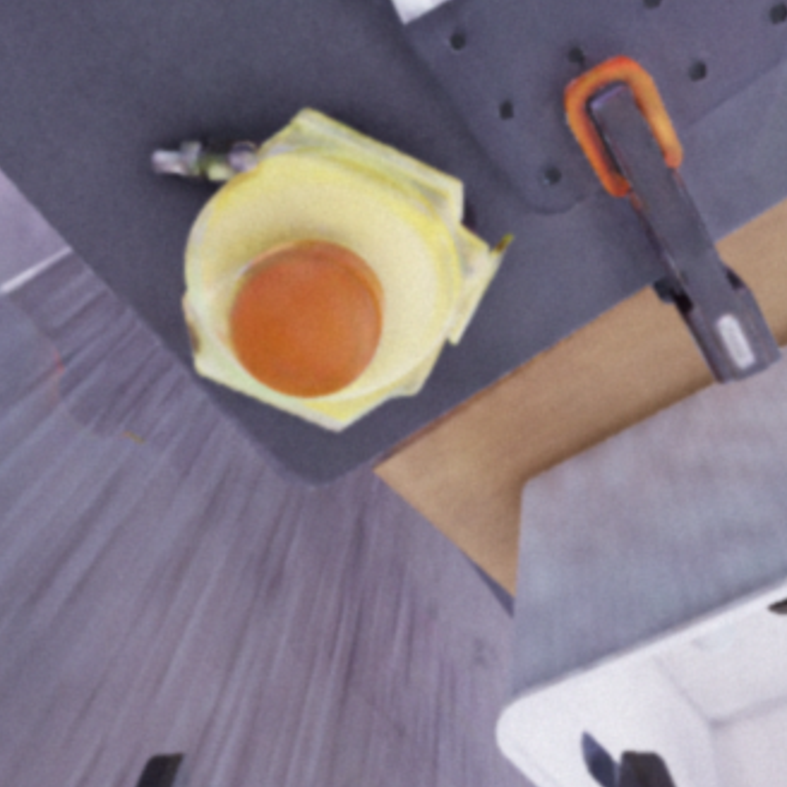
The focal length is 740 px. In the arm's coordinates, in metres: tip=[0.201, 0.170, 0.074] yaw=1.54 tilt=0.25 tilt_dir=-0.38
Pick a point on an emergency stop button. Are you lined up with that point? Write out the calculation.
Emergency stop button: at (284, 265)
Where the gripper would land: (439, 365)
Error right in the image: about -0.035 m
Error up in the image: about 0.070 m
Image right, in the arm's axes = (cos(yaw), sin(yaw)) = (cos(1.54), sin(1.54)) = (0.031, 1.000)
Image up, in the arm's axes = (-sin(yaw), cos(yaw)) = (-1.000, 0.031)
Move = error right * image right + error up * image up = -0.035 * (0.031, 1.000) + 0.070 * (-1.000, 0.031) = (-0.071, -0.033) m
New position = tip + move = (0.201, 0.170) + (-0.071, -0.033) = (0.130, 0.137) m
Distance to move = sqrt((-0.071)^2 + (-0.033)^2) = 0.078 m
Lined up (within 0.02 m)? 0.078 >= 0.02, so no
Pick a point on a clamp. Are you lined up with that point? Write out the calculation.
Clamp: at (632, 130)
Where the gripper would land: (439, 365)
Error right in the image: about 0.054 m
Error up in the image: about 0.094 m
Image right, in the arm's axes = (cos(yaw), sin(yaw)) = (cos(1.54), sin(1.54)) = (0.031, 1.000)
Image up, in the arm's axes = (-sin(yaw), cos(yaw)) = (-1.000, 0.031)
Move = error right * image right + error up * image up = 0.054 * (0.031, 1.000) + 0.094 * (-1.000, 0.031) = (-0.092, 0.057) m
New position = tip + move = (0.201, 0.170) + (-0.092, 0.057) = (0.109, 0.227) m
Distance to move = sqrt((-0.092)^2 + 0.057^2) = 0.108 m
Lined up (within 0.02 m)? 0.108 >= 0.02, so no
